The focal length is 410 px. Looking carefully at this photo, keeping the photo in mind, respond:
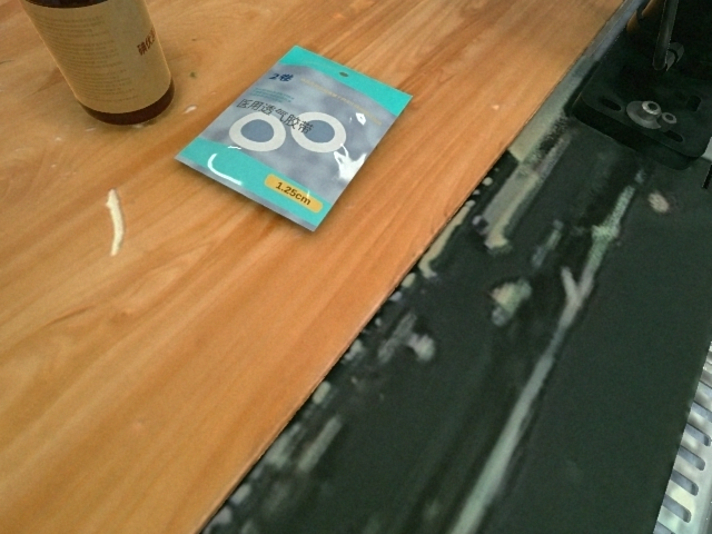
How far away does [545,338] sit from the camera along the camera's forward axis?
0.551 ft

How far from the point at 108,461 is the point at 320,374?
7.4 centimetres

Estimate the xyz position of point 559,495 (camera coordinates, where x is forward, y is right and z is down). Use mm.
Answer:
(141, 69, 78)

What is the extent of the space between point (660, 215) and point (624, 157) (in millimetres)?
38

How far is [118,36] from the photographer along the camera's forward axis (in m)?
0.165

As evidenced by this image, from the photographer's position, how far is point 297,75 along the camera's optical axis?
214mm

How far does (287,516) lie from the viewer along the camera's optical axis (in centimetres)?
13.1

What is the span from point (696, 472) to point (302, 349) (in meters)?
0.150

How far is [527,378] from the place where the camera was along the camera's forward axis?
159 mm

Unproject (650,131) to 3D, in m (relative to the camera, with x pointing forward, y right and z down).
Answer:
(0.219, 0.156, -0.071)

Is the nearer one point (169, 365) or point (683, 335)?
point (169, 365)

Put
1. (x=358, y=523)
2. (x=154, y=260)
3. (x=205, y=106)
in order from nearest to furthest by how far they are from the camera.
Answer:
(x=358, y=523), (x=154, y=260), (x=205, y=106)

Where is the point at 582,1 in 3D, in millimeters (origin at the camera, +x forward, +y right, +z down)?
(296, 162, -190)

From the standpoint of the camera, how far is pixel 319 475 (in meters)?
0.137

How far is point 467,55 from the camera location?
25.4 centimetres

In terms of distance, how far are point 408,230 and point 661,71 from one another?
0.555 ft

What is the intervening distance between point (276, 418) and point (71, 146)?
6.24 inches

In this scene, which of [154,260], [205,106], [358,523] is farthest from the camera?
[205,106]

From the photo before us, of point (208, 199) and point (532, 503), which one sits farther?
point (208, 199)

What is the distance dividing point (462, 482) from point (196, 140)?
0.593 ft

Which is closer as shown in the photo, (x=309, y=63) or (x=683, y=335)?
(x=683, y=335)

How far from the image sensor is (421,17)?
26.8 cm

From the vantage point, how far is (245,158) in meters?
0.187
